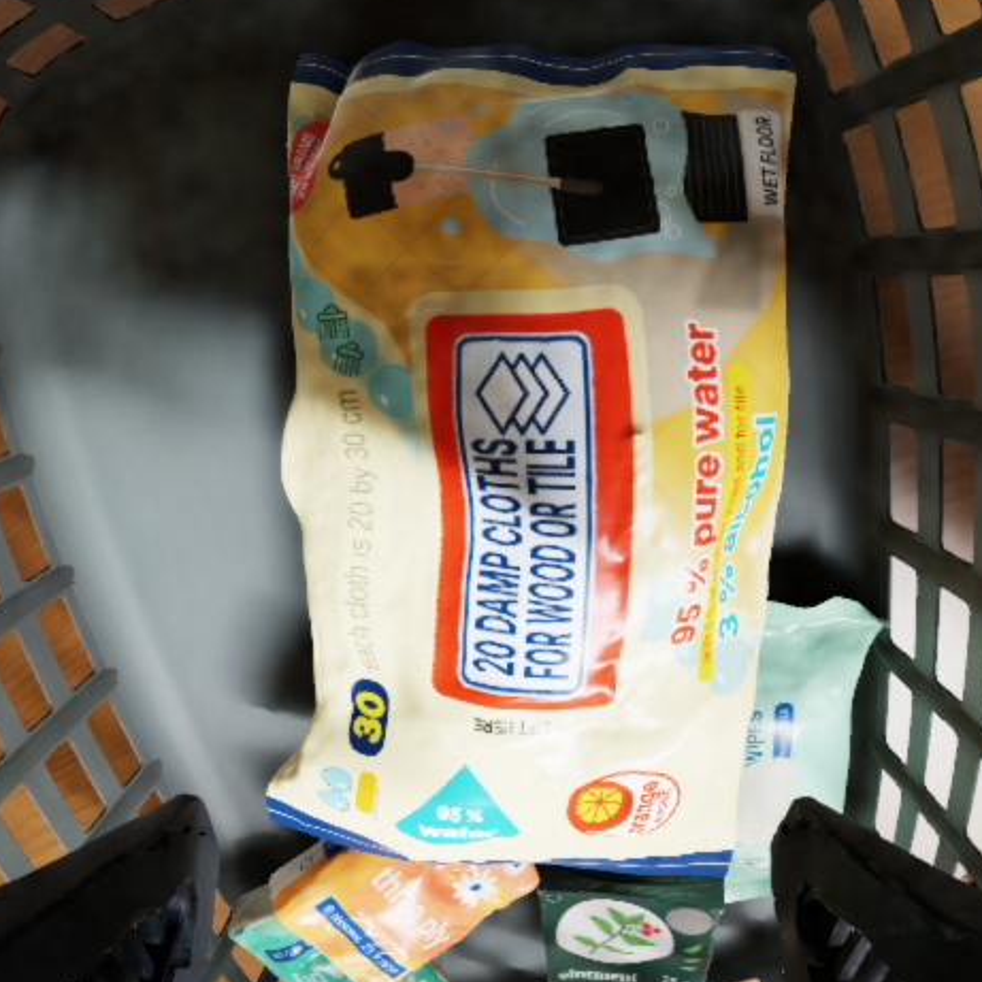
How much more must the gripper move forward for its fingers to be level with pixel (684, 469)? 62 mm.
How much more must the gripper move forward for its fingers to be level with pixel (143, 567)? 116 mm.
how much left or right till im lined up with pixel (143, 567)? 110 mm left.
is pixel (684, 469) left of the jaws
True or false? False.
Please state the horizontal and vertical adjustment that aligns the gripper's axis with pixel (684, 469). 37 mm right / 38 mm up.
